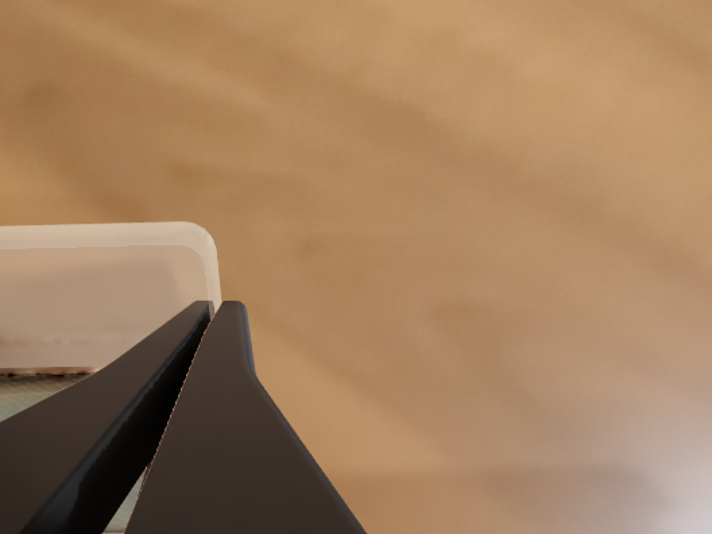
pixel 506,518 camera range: 18 cm
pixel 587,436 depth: 18 cm
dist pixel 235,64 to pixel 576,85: 7 cm
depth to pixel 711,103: 19 cm
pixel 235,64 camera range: 19 cm
